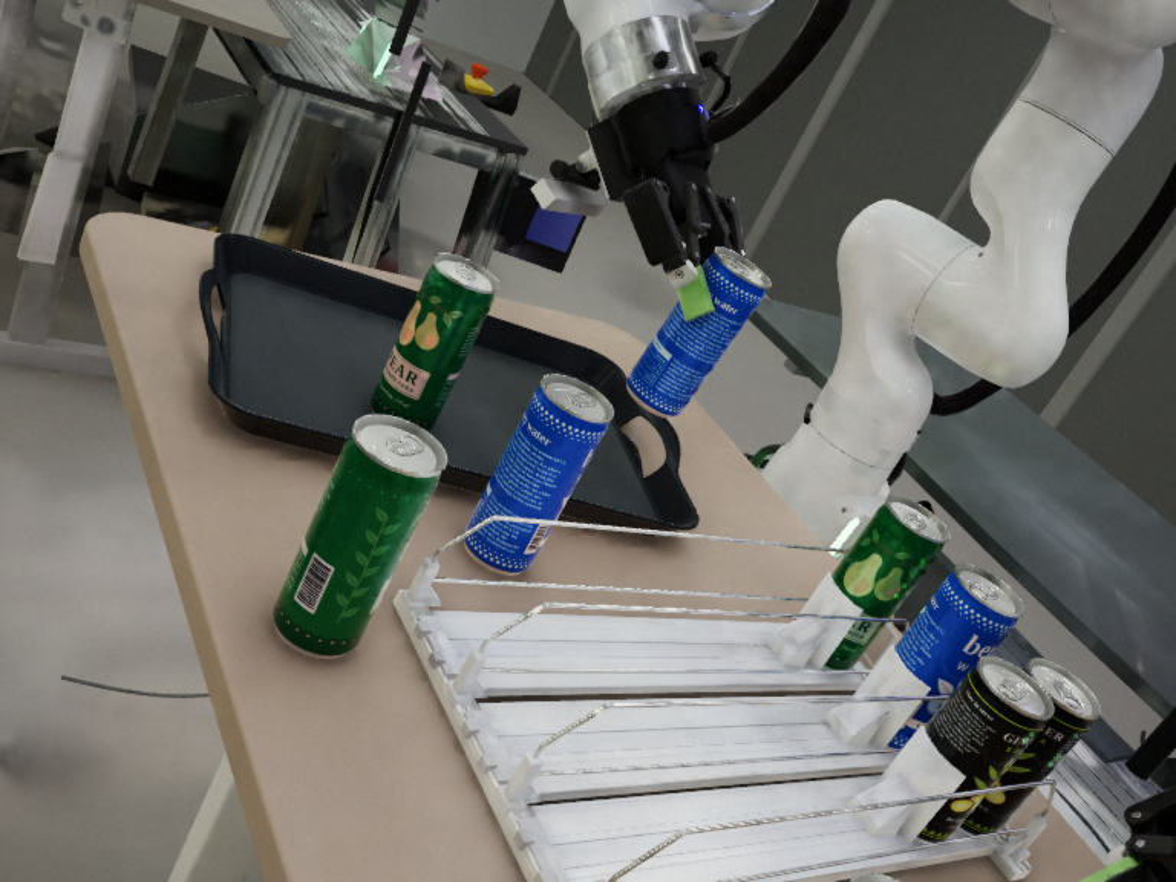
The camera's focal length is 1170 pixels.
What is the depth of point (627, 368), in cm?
121.9
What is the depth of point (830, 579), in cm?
84.9
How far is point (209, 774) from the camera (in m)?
1.715
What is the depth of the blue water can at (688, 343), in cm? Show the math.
True size ~ 14.1 cm
Edges: (643, 408), (747, 260)
Apparent size = sqrt((747 - 643)**2 + (408 - 260)**2) = 181 px
Depth = focal length * true size / apparent size = 1170 * 14.1 / 181 = 91.1 cm
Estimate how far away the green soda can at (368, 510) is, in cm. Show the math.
True size ~ 13.7 cm
Edges: (301, 652), (410, 422)
Apparent size = sqrt((410 - 301)**2 + (652 - 422)**2) = 255 px
Depth = focal length * true size / apparent size = 1170 * 13.7 / 255 = 62.9 cm
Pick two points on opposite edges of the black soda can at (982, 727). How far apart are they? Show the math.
True size ~ 7.6 cm
Edges: (951, 763), (1027, 675)
Apparent size = sqrt((1027 - 951)**2 + (763 - 675)**2) = 116 px
